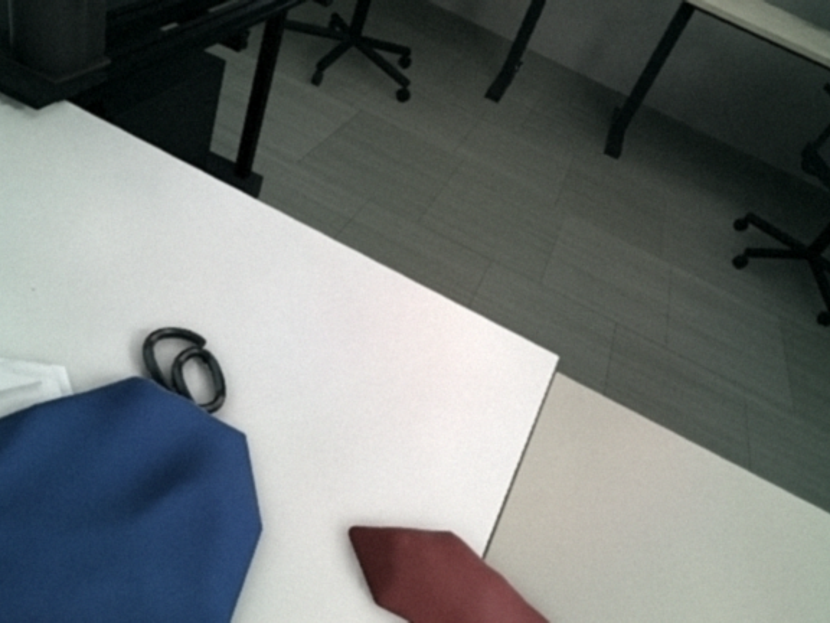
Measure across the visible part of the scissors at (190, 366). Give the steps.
Physical size ≈ 7.3 cm
Endpoints: (144, 340), (226, 386)
Size in pixels = √((226 - 144)² + (386 - 340)²) = 94 px
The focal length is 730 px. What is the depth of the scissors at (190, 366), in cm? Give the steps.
Depth = focal length · physical size / size in pixels = 730 · 7.3 / 94 = 56.7 cm
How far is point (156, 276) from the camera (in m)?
0.633
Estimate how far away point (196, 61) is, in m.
1.449
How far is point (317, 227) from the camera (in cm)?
210.6
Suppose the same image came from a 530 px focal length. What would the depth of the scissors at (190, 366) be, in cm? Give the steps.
Depth = focal length · physical size / size in pixels = 530 · 7.3 / 94 = 41.2 cm
